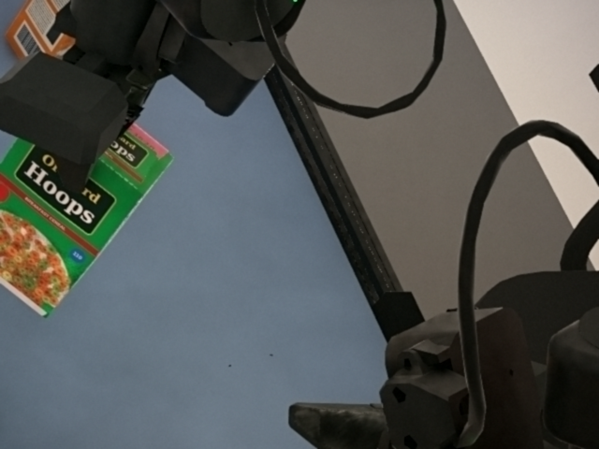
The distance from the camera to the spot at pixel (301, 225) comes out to 1.5 m.
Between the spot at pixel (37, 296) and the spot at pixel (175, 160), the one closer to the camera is the spot at pixel (37, 296).
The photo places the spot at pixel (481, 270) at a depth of 2.9 m.
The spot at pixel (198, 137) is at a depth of 1.5 m.
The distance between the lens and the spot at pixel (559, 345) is 0.7 m.
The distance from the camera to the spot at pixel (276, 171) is 1.5 m.
